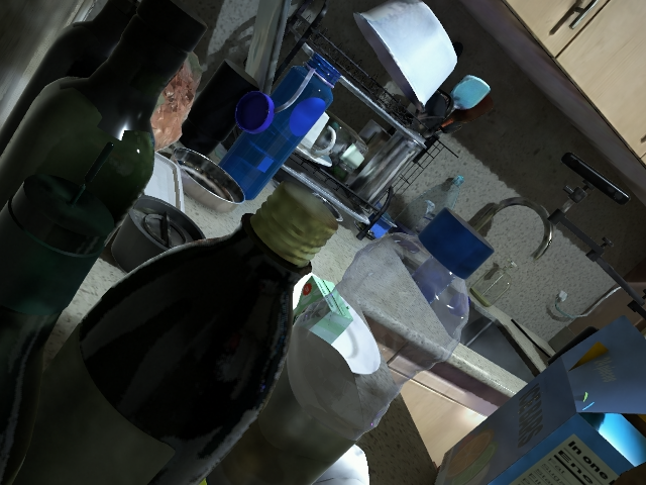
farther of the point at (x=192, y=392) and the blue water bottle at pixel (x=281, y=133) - The blue water bottle at pixel (x=281, y=133)
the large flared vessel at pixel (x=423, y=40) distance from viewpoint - 113.1 cm
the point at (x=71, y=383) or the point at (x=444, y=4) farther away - The point at (x=444, y=4)
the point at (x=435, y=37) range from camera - 113.5 cm
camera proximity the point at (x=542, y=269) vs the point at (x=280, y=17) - The point at (x=280, y=17)
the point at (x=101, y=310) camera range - 23.2 cm
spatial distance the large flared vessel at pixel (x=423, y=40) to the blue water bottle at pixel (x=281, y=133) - 42.8 cm
